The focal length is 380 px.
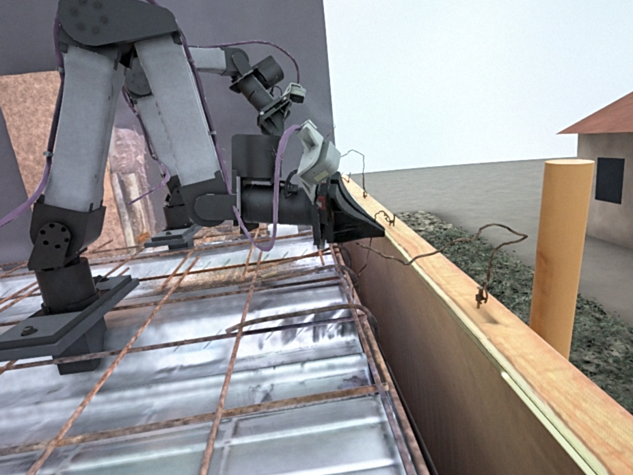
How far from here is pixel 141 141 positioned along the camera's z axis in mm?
1192

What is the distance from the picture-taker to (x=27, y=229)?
3.999ft

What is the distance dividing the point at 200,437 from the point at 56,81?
44.87 inches

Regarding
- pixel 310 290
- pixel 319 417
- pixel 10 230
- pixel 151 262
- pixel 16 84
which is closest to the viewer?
pixel 319 417

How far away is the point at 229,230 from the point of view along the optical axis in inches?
50.60

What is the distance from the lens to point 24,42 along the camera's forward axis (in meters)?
1.099

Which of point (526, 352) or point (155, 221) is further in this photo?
point (155, 221)

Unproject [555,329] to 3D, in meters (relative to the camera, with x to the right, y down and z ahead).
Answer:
(0.390, 0.149, 0.612)

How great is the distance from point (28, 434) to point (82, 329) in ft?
0.416

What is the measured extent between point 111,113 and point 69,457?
390 mm

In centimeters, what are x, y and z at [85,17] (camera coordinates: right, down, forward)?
(-26.2, -25.0, 43.3)

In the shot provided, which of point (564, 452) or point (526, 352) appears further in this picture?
point (526, 352)

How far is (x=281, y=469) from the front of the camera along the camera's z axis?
0.306 meters

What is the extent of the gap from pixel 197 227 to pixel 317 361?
666 mm

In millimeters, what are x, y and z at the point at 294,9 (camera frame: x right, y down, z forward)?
(-67, -696, 1154)

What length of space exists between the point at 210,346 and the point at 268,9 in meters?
1.029

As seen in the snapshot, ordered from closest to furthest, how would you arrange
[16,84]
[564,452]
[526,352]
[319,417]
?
1. [564,452]
2. [526,352]
3. [319,417]
4. [16,84]

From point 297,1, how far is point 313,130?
897 mm

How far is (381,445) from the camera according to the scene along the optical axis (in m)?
0.316

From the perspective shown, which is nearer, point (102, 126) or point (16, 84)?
point (102, 126)

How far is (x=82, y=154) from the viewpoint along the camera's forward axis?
1.588 ft

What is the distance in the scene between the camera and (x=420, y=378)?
484 millimetres

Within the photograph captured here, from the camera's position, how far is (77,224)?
491mm
